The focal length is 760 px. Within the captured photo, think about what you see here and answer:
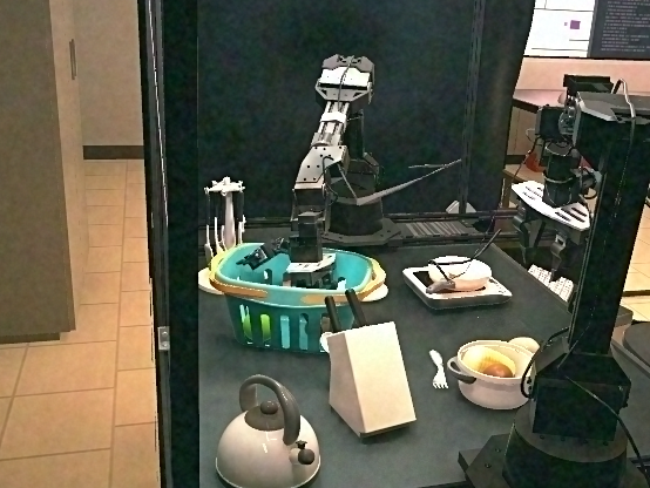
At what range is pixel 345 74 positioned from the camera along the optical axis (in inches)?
55.33

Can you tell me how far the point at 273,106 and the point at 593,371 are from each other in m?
1.136

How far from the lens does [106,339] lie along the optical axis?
2864 mm

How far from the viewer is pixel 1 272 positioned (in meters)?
2.693

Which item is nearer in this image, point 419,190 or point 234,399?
point 234,399

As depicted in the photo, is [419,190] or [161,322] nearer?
[161,322]

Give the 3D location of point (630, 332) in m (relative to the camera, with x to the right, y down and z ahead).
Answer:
(0.630, 0.183, 1.530)

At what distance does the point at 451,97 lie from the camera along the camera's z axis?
1.810 metres

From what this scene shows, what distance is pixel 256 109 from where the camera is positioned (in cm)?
172.3

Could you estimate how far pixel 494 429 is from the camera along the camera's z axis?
1.023 m

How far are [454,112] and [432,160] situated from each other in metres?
0.132

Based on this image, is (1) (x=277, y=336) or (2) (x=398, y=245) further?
(2) (x=398, y=245)

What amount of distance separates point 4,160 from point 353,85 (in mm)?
1628

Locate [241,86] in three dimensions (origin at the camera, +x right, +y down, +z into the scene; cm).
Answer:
(-18.6, -35.1, 169.0)

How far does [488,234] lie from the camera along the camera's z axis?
5.787 feet

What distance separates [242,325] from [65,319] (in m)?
1.801

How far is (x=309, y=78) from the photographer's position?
1811mm
